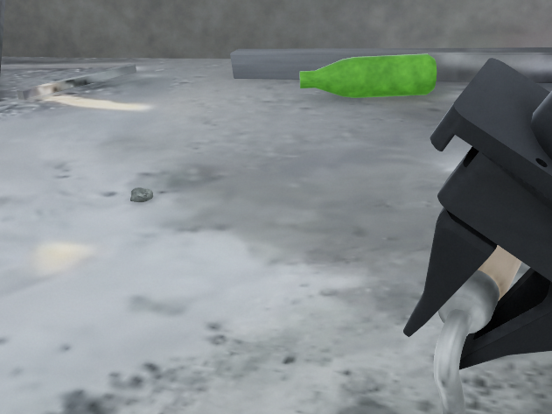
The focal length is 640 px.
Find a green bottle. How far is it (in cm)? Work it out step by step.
Position in the image: (380, 72)
Edges: (300, 79), (436, 73)
Size in pixels = √((436 − 300)² + (79 − 73)²) = 136 px
Real size ≈ 21.9 cm
Distance from the camera = focal length × real size ÷ size in pixels = 640 × 21.9 ÷ 136 = 103.1 cm
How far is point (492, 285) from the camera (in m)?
0.257
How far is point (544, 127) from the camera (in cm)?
19.5
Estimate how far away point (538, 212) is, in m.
0.191
